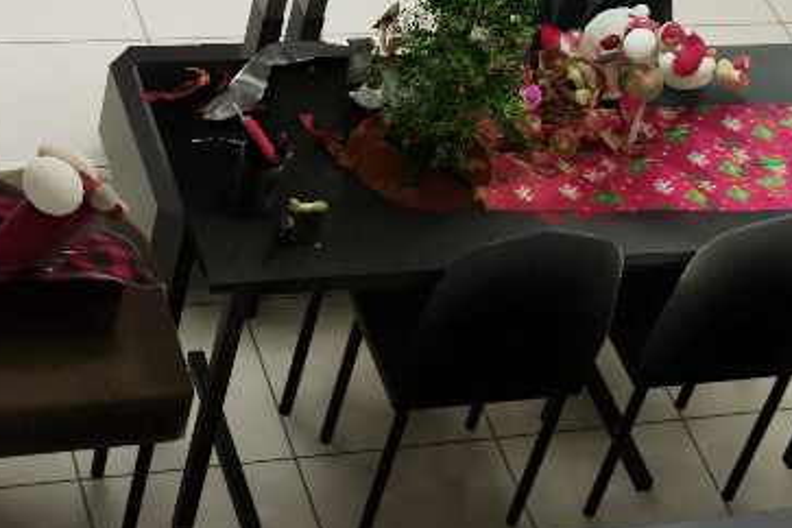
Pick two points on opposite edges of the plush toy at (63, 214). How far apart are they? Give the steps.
Real size: about 20.1 cm
Opposite edges: (39, 263), (90, 161)
Apparent size = sqrt((90 - 39)^2 + (263 - 161)^2) = 114 px
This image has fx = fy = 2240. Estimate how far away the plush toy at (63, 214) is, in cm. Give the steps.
Distance from the camera = focal length * real size / apparent size = 2240 * 20.1 / 114 = 394.9 cm
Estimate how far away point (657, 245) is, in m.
4.343
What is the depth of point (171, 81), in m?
4.382
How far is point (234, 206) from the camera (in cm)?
415.5
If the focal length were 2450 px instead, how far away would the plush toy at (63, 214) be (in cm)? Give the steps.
Distance from the camera = focal length * real size / apparent size = 2450 * 20.1 / 114 = 432.0 cm
